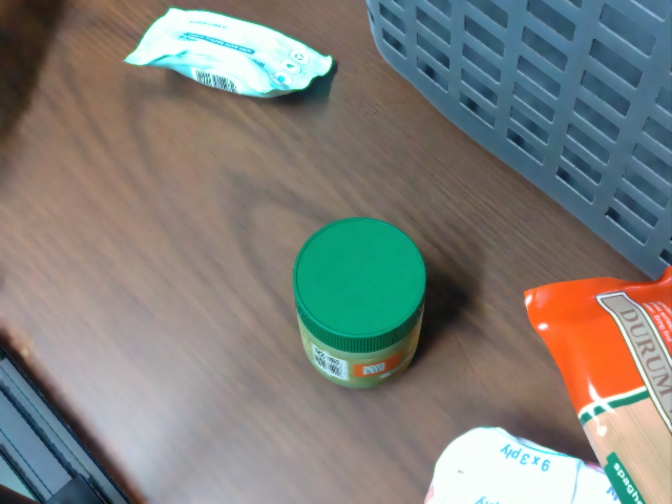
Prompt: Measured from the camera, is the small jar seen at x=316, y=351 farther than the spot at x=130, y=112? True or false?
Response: false

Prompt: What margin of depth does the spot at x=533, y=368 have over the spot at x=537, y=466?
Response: 9.9 cm

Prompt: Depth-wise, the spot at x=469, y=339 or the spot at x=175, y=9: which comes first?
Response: the spot at x=469, y=339

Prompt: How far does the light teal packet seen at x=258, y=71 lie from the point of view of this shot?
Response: 53.2 cm

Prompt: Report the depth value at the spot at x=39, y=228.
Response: 53.3 cm

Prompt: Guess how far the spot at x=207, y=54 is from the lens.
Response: 54.2 cm

